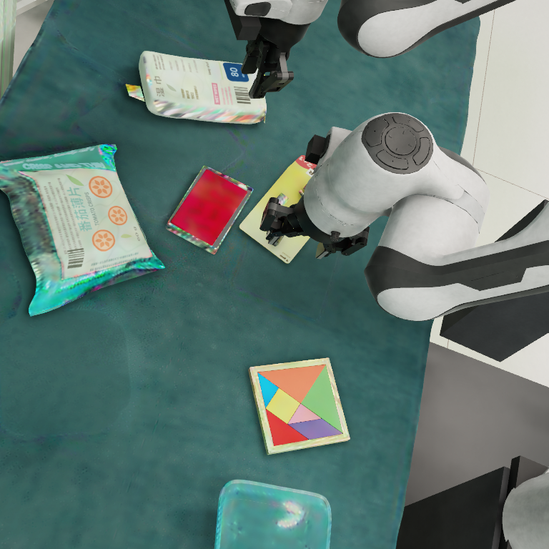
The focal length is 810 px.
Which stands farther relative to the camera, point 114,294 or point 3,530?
point 114,294

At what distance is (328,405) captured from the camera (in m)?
1.10

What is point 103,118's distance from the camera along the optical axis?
1201 millimetres

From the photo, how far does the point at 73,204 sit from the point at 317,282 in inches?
14.43

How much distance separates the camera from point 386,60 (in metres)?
1.44

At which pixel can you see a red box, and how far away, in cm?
[207,218], 116.2 cm

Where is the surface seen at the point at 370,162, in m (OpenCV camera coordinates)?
(0.095, -0.110, 0.797)

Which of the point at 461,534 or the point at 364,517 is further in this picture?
the point at 461,534

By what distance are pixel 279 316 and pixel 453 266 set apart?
16.40 inches

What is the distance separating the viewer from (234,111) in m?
1.24

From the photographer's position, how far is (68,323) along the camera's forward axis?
1.05 metres

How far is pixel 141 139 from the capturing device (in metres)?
1.21

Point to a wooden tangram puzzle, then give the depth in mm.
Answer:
[327,362], 1133 mm

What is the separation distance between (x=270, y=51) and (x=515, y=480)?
2.234 feet

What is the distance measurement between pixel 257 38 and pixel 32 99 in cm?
34.4

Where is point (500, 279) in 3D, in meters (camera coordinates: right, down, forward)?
(0.209, 0.005, 0.750)

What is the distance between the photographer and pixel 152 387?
3.438 ft

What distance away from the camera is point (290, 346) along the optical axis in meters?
1.14
